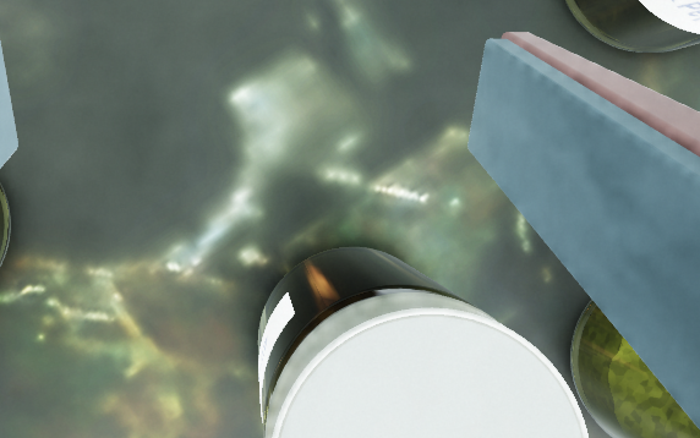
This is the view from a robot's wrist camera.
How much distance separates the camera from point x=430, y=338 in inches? 5.8 inches
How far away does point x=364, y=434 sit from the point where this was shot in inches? 5.7 inches
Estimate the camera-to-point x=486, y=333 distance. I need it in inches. 5.9 inches
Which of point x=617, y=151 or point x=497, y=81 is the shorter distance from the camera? Point x=617, y=151
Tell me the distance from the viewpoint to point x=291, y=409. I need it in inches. 5.6 inches
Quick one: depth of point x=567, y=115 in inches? 2.9 inches
